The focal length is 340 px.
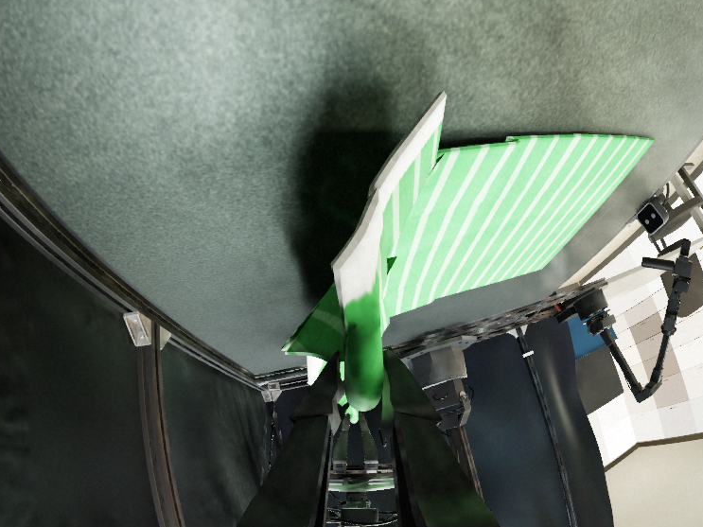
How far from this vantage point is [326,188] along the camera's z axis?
239 mm

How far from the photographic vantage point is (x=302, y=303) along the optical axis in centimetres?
40.9

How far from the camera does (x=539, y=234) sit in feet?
1.282

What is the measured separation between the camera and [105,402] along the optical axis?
0.218 metres

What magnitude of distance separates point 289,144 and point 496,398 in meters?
0.923

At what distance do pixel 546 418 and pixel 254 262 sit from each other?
3.092 ft

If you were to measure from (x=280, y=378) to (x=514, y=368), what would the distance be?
670 millimetres

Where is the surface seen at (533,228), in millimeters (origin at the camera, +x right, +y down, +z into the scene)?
(222, -43, 370)

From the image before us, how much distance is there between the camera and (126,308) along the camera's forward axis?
0.941 feet

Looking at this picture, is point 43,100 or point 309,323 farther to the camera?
point 309,323

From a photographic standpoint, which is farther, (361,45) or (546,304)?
(546,304)

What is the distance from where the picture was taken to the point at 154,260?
25.8cm

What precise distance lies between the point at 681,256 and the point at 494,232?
63.8cm

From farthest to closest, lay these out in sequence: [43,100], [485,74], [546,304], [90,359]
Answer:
[546,304] → [90,359] → [485,74] → [43,100]

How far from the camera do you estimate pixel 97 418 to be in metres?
0.200

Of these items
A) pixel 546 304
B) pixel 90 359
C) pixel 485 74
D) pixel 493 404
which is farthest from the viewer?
pixel 493 404

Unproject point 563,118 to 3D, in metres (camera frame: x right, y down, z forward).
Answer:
(0.170, -0.116, 0.217)

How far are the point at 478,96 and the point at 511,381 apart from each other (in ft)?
2.980

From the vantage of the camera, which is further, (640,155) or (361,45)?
(640,155)

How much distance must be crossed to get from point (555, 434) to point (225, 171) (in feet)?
3.449

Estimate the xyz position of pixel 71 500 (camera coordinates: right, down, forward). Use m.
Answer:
(-0.191, 0.162, 0.132)

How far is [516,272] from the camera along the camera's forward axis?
0.502 metres

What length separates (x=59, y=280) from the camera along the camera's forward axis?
0.199 metres
